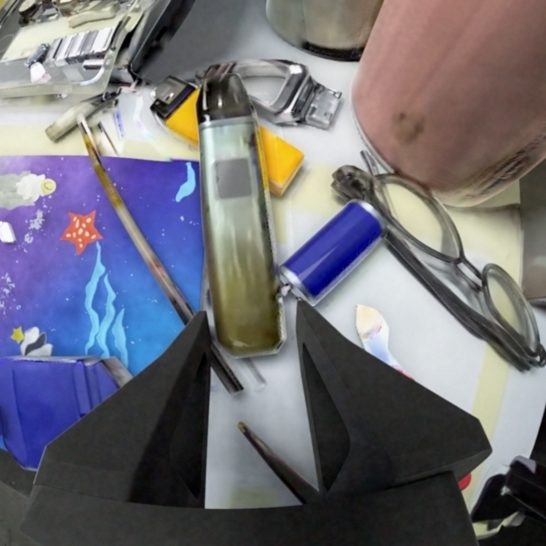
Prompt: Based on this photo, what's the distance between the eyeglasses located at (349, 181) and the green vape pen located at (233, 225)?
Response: 2.1 inches.

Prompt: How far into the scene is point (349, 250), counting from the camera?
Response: 4.8 inches.

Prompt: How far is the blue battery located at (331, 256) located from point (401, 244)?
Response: 1.5 inches.

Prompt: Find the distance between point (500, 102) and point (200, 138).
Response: 4.3 inches.

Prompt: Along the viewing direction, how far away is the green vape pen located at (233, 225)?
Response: 4.6 inches.

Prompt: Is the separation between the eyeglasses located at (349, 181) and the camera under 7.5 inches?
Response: Yes.

